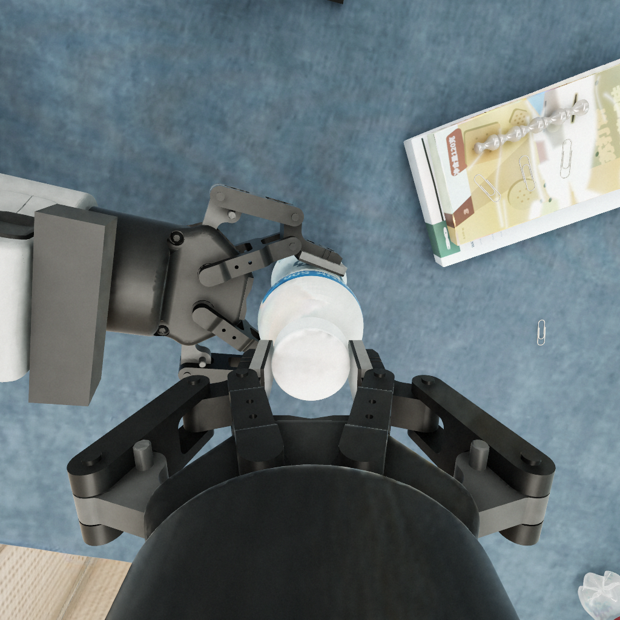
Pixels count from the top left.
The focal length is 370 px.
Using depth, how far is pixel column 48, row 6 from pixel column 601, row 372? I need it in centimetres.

60.2

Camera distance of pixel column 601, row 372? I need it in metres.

0.394

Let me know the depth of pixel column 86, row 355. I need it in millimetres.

174

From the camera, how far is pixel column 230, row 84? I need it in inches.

12.2

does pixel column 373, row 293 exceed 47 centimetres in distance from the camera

No

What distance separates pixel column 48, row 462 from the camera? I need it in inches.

17.1

